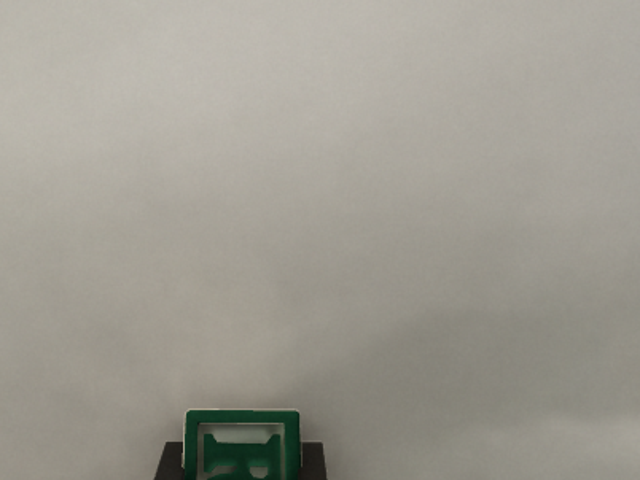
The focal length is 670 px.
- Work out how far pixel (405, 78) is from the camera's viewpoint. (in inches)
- 10.5 inches
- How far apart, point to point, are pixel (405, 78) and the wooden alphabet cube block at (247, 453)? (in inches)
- 6.4 inches
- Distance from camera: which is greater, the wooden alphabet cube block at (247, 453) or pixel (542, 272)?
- pixel (542, 272)
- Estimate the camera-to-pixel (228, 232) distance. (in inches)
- 9.2 inches
